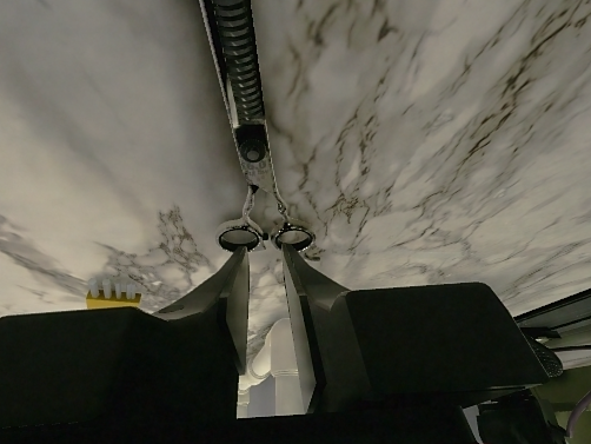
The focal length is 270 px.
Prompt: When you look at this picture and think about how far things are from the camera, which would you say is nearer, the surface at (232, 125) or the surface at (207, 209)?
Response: The surface at (232, 125)

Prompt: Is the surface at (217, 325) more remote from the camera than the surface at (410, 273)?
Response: No

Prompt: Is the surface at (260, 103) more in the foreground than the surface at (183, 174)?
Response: Yes

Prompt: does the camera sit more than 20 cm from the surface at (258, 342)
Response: Yes

